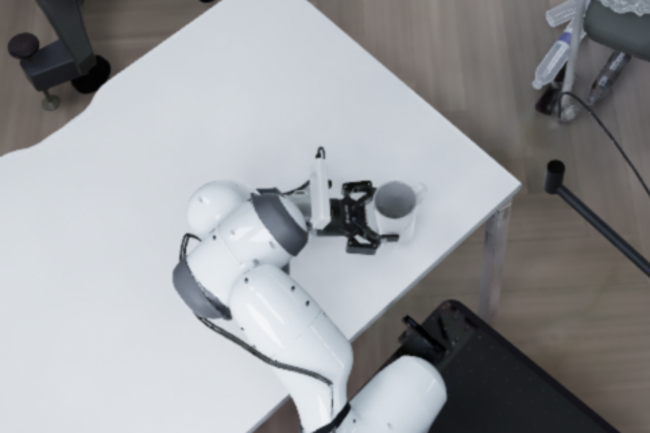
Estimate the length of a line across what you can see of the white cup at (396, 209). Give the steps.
Real span ≈ 8.8 cm
Edges: (373, 202), (415, 216)
Span in pixels = √((415 - 373)² + (216 - 202)²) = 44 px
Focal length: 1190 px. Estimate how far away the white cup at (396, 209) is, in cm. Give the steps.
Distance = focal length · real span / span in pixels = 1190 · 8.8 / 44 = 238.0 cm
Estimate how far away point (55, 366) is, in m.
2.218
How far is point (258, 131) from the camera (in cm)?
251.1
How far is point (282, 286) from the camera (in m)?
1.685
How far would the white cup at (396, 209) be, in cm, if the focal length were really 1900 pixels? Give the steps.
Distance = focal length · real span / span in pixels = 1900 · 8.8 / 44 = 380.0 cm
